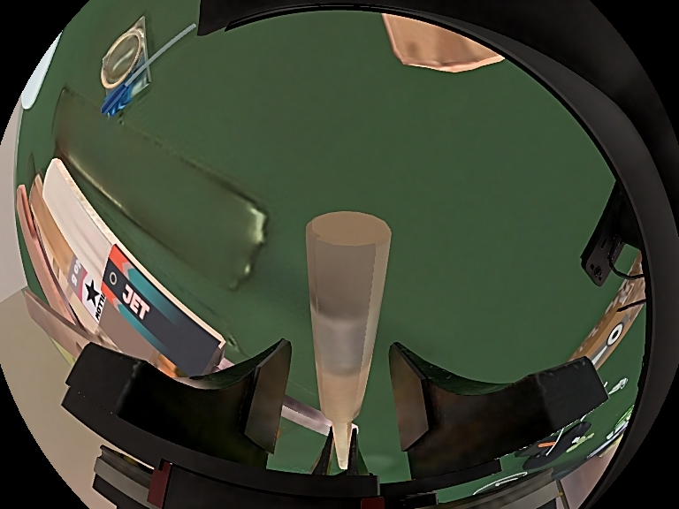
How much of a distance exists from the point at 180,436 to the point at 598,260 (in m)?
0.404

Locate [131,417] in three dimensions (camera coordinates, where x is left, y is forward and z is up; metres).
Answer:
(0.035, 0.024, -0.027)

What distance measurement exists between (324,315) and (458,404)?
0.060 meters

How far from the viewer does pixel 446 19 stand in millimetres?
9

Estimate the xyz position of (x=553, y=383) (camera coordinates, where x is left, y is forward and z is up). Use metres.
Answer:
(-0.037, 0.027, -0.022)

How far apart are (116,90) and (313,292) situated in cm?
38.2

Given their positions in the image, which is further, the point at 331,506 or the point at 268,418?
the point at 268,418

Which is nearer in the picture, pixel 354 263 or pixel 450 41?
pixel 354 263

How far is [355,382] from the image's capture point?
0.123 metres

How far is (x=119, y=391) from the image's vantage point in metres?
0.024

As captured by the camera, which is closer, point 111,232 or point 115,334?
point 111,232

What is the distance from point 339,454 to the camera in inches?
9.42

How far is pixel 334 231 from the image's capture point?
0.279 ft

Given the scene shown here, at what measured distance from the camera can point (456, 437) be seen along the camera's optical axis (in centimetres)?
5.1

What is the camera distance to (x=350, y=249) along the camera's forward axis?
78 mm

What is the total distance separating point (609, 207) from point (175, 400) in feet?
1.371

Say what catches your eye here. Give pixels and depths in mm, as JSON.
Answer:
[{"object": "blue handled screwdriver", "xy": [110, 103], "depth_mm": 186}, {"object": "bat", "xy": [182, 340], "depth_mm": 281}]

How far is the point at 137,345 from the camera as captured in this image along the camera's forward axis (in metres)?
0.309
